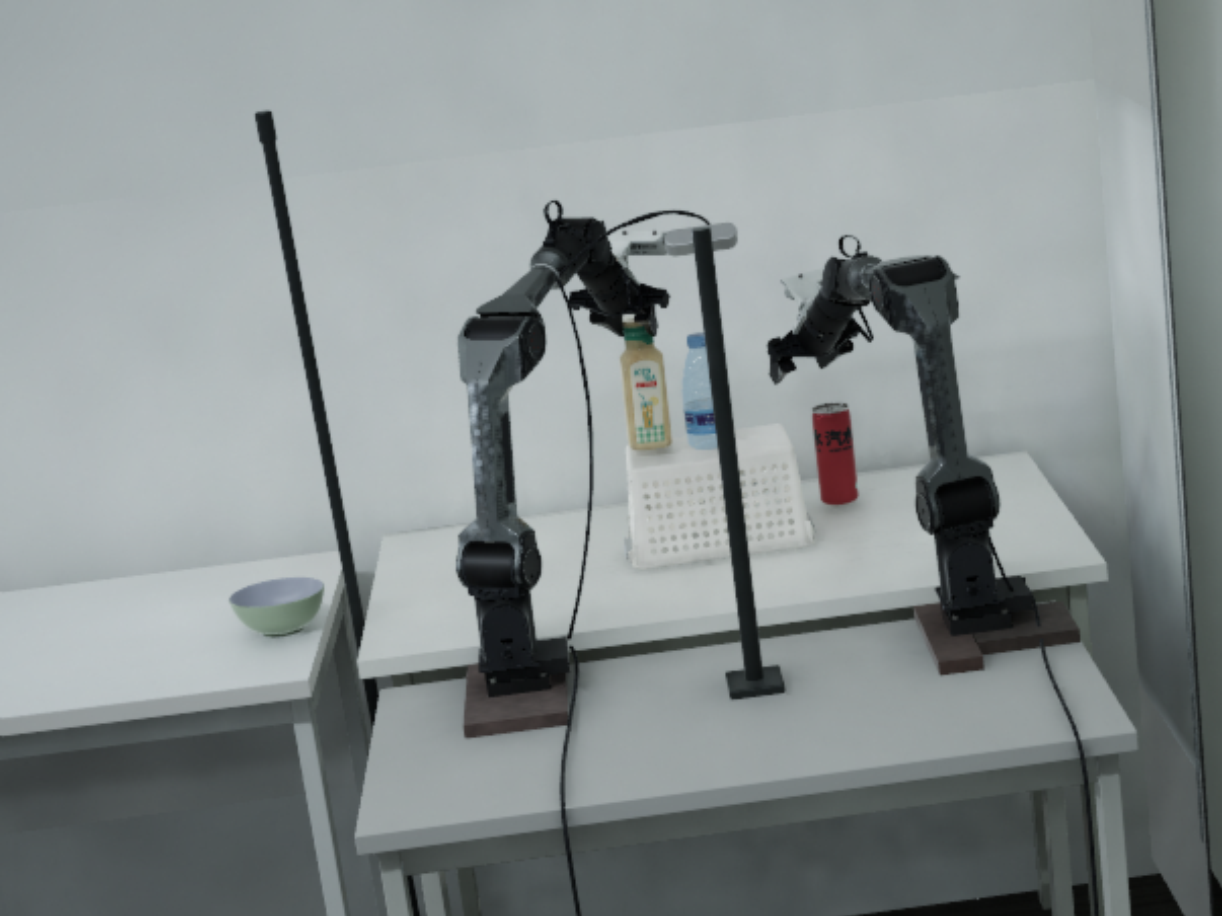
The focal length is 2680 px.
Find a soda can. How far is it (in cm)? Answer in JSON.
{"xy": [833, 491], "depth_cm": 396.7}
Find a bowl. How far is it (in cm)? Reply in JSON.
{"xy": [290, 606], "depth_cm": 362.4}
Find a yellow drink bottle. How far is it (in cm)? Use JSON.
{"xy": [641, 384], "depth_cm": 377.3}
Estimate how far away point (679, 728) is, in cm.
327.5
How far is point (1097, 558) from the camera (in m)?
3.61
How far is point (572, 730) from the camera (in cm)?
331.0
